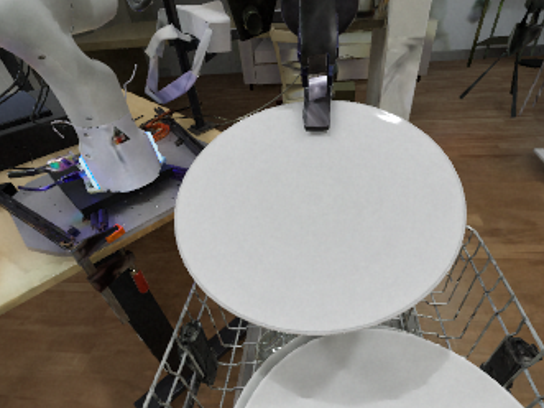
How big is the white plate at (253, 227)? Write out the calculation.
True size ≈ 19.7 cm
Edges: (174, 217), (466, 217)
Size in pixels = 466 - 174 = 292 px
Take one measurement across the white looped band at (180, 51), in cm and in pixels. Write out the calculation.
True size ≈ 23.4 cm
Edges: (146, 54), (231, 49)
Size in pixels = √((231 - 146)² + (54 - 49)²) = 85 px
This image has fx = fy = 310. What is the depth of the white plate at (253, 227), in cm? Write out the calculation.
Depth = focal length · true size / size in pixels = 310 · 19.7 / 292 = 20.9 cm
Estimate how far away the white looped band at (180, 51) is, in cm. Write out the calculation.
Depth = focal length · true size / size in pixels = 310 · 23.4 / 85 = 85.3 cm
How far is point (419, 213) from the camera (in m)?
0.208
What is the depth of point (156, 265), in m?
1.651
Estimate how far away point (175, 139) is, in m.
0.943
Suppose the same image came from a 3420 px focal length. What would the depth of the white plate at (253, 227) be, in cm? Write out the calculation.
Depth = focal length · true size / size in pixels = 3420 · 19.7 / 292 = 230.7 cm
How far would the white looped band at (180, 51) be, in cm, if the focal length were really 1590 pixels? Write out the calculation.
Depth = focal length · true size / size in pixels = 1590 · 23.4 / 85 = 437.7 cm
